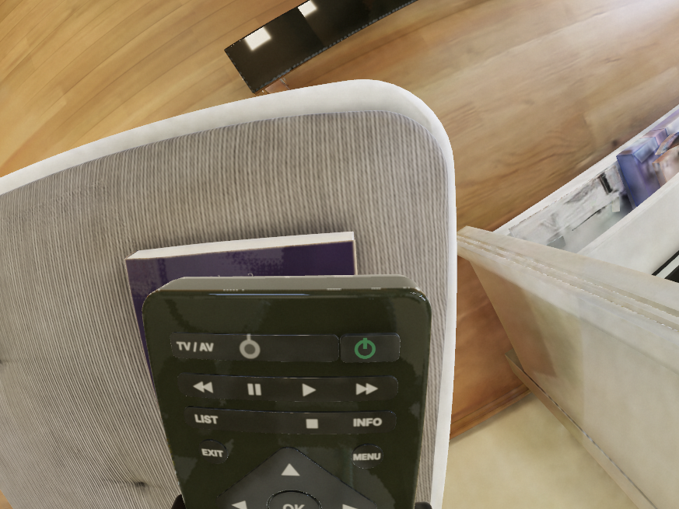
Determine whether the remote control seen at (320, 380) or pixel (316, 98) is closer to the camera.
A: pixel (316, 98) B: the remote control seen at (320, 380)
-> B
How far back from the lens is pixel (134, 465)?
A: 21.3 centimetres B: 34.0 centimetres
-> A
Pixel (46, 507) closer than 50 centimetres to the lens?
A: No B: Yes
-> B
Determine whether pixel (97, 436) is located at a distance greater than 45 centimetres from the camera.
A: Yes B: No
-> B
